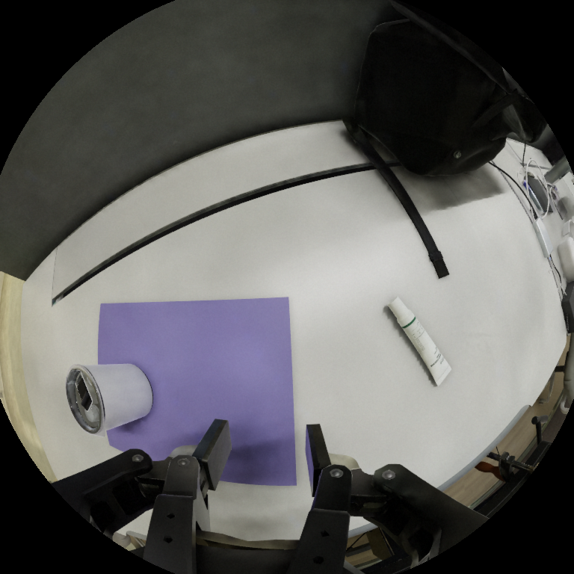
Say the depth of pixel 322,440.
Approximately 8.0 cm.
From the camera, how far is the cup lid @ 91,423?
About 13.3 cm from the camera.
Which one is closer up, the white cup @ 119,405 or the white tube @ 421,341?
The white cup is nearer the lens.
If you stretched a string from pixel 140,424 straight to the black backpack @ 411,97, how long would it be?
64.5 cm or so.
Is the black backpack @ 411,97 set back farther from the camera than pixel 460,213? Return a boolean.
False
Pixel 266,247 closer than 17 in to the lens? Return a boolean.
True
